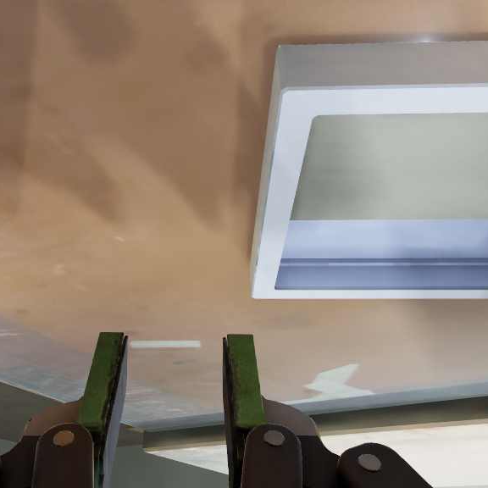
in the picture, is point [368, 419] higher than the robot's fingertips no
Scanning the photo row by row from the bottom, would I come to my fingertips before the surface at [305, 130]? yes
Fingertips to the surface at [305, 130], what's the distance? 77 mm
